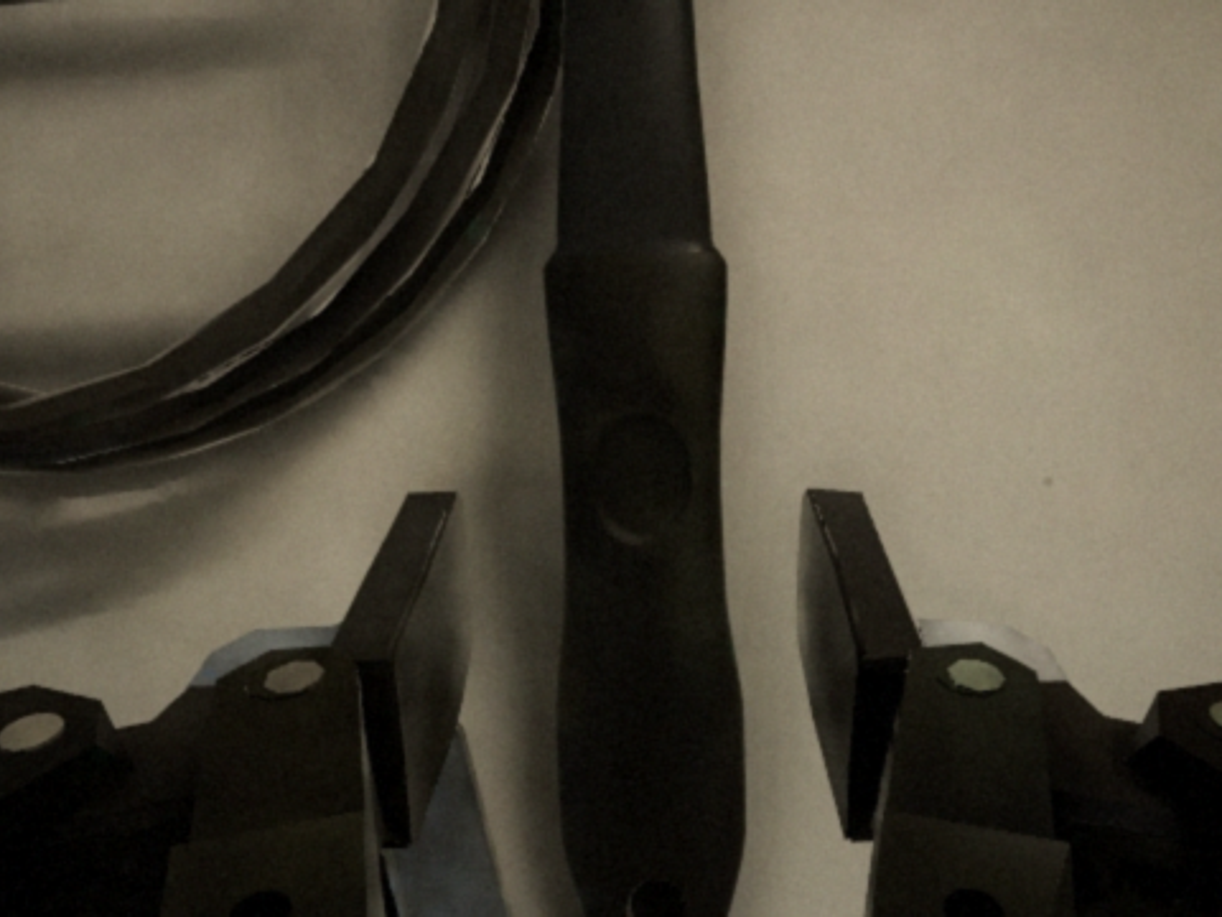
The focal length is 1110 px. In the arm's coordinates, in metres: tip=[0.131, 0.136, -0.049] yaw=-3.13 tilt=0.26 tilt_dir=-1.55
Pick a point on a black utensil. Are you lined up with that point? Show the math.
Black utensil: at (607, 322)
Where the gripper would land: (640, 533)
Gap right in the image ≈ -0.005 m
Gap up in the image ≈ 0.029 m
Image right, in the arm's axes = (cos(yaw), sin(yaw)) = (cos(-3.13), sin(-3.13)) = (-1.000, -0.012)
Image up, in the arm's axes = (-sin(yaw), cos(yaw)) = (0.012, -1.000)
Move = gap right × image right + gap up × image up = -0.005 × (-1.000, -0.012) + 0.029 × (0.012, -1.000) = (0.005, -0.029) m
Goal = tip + move = (0.131, 0.136) + (0.005, -0.029) = (0.136, 0.107) m
Distance to move = √(0.005² + (-0.029)²) = 0.029 m
Lined up (within 0.02 m)? 0.029 ≥ 0.02, so no
